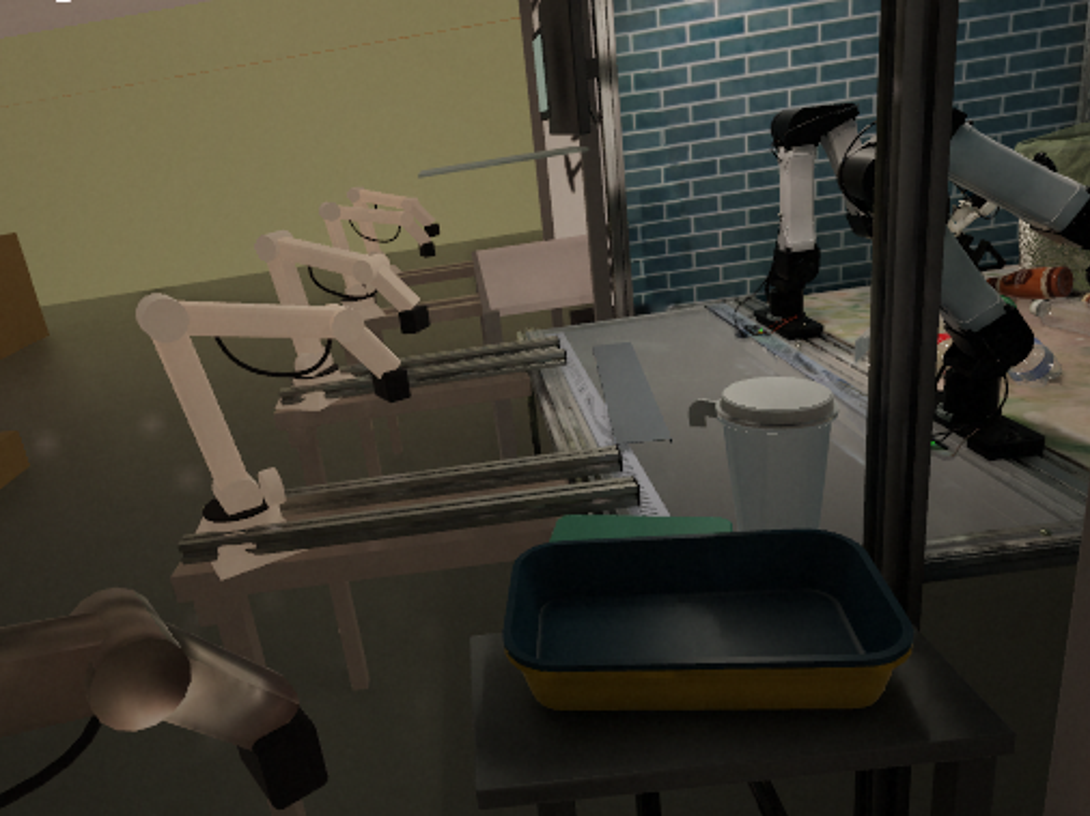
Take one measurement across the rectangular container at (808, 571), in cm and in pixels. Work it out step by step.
Actual size ~ 32.3 cm
Edge pixels: (506, 603), (896, 597)
Size in the image = sqrt((896 - 506)**2 + (603 - 597)**2) = 390 px
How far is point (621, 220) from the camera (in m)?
1.86
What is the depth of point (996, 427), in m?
1.02
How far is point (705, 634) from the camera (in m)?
0.73
